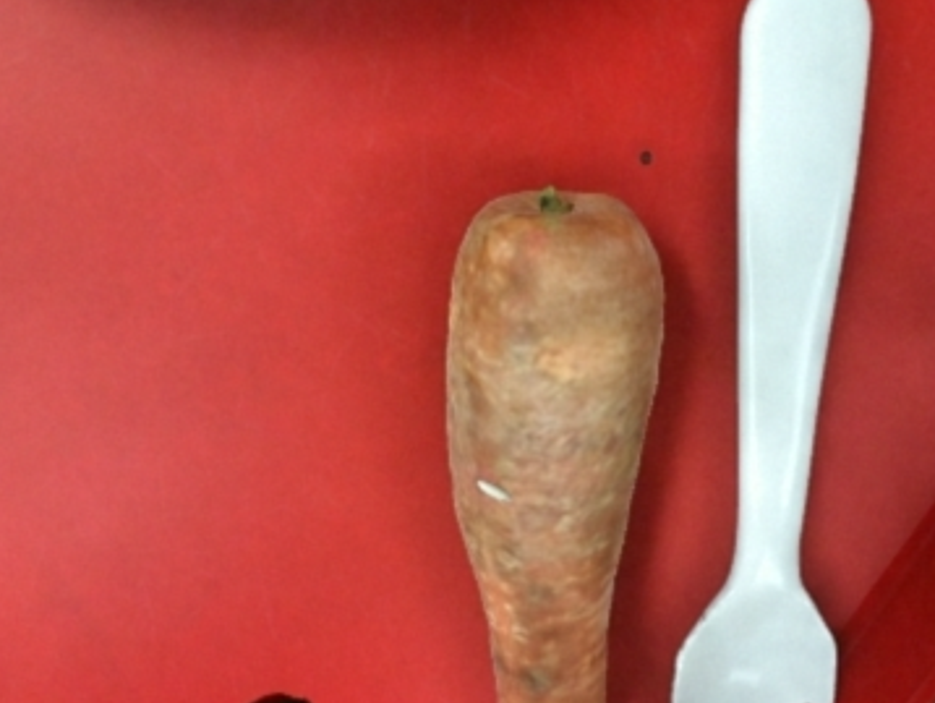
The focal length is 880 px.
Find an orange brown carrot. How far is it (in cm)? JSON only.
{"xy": [552, 500], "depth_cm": 13.3}
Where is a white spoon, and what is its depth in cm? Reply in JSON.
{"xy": [800, 239], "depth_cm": 14.3}
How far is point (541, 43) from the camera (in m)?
0.137
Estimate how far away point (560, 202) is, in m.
0.129
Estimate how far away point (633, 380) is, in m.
0.128
